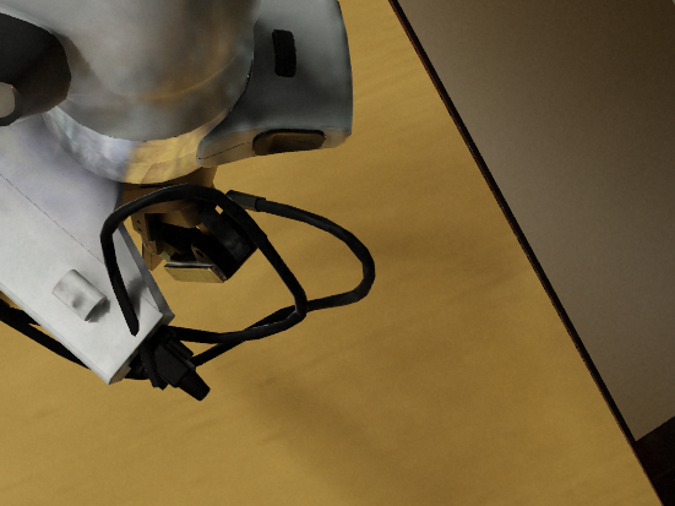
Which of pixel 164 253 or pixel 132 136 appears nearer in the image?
pixel 132 136

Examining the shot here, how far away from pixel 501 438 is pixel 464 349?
0.181ft

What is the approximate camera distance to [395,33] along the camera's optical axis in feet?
3.212

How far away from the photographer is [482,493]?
89.3cm

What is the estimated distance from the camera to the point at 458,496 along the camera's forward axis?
0.890 meters

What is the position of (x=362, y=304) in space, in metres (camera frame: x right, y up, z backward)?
(0.014, -0.030, -0.919)

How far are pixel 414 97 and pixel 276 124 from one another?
0.350 meters

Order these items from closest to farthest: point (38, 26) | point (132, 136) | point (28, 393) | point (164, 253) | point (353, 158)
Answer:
point (38, 26), point (132, 136), point (164, 253), point (28, 393), point (353, 158)

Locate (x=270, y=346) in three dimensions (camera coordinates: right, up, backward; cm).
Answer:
(-3.9, -5.3, -90.4)

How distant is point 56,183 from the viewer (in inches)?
25.05

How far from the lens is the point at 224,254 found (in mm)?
728

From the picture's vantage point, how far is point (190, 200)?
2.295 ft

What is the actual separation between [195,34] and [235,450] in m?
0.398

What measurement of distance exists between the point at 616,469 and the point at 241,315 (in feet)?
0.761

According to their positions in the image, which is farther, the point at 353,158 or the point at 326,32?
the point at 353,158

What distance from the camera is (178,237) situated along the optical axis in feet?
2.543

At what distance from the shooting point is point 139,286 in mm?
624

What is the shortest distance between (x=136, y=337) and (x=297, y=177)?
0.332m

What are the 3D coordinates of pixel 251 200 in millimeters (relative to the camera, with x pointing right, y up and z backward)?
(-36, 22, -653)

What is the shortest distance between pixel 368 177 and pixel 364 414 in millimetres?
146

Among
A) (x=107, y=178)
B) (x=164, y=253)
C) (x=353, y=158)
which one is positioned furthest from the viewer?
(x=353, y=158)

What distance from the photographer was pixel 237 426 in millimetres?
886

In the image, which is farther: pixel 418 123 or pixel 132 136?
pixel 418 123
